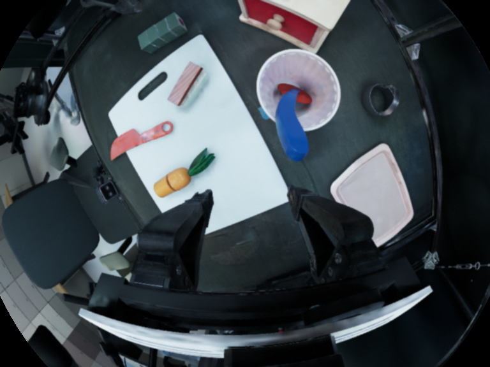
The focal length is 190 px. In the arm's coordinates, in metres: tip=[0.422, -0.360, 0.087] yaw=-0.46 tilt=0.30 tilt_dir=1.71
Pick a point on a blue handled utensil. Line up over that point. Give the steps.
Blue handled utensil: at (296, 145)
Going straight down, the gripper lands at: (261, 151)
Offset right in the picture ≈ 0.039 m
Offset up in the picture ≈ 0.033 m
Picture right, in the arm's axes = (cos(yaw), sin(yaw)) = (cos(-0.46), sin(-0.46)) = (0.896, -0.444)
Picture up, in the arm's axes = (-sin(yaw), cos(yaw)) = (0.444, 0.896)
Move = offset right × picture right + offset up × picture up = 0.039 × (0.896, -0.444) + 0.033 × (0.444, 0.896) = (0.050, 0.012) m
New position = tip + move = (0.422, -0.360) + (0.050, 0.012) = (0.472, -0.348) m
Distance to move = √(0.050² + 0.012²) = 0.051 m
Lined up before moving (within 0.02 m)? 0.051 ≥ 0.02, so no
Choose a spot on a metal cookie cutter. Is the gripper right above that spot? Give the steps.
Metal cookie cutter: at (365, 93)
Going straight down, the gripper lands at: (261, 151)
Offset right in the picture ≈ 0.182 m
Offset up in the picture ≈ 0.114 m
Picture right, in the arm's axes = (cos(yaw), sin(yaw)) = (cos(-0.46), sin(-0.46)) = (0.896, -0.444)
Picture up, in the arm's axes = (-sin(yaw), cos(yaw)) = (0.444, 0.896)
Move = offset right × picture right + offset up × picture up = 0.182 × (0.896, -0.444) + 0.114 × (0.444, 0.896) = (0.214, 0.021) m
New position = tip + move = (0.422, -0.360) + (0.214, 0.021) = (0.636, -0.339) m
Distance to move = √(0.214² + 0.021²) = 0.215 m
Lined up (within 0.02 m)? 0.215 ≥ 0.02, so no
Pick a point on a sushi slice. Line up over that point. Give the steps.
Sushi slice: at (145, 46)
Going straight down, the gripper lands at: (261, 151)
Offset right in the picture ≈ -0.208 m
Offset up in the picture ≈ 0.219 m
Picture right, in the arm's axes = (cos(yaw), sin(yaw)) = (cos(-0.46), sin(-0.46)) = (0.896, -0.444)
Picture up, in the arm's axes = (-sin(yaw), cos(yaw)) = (0.444, 0.896)
Move = offset right × picture right + offset up × picture up = -0.208 × (0.896, -0.444) + 0.219 × (0.444, 0.896) = (-0.089, 0.289) m
New position = tip + move = (0.422, -0.360) + (-0.089, 0.289) = (0.333, -0.071) m
Distance to move = √((-0.089)² + 0.289²) = 0.302 m
Lined up before moving (within 0.02 m)? 0.302 ≥ 0.02, so no
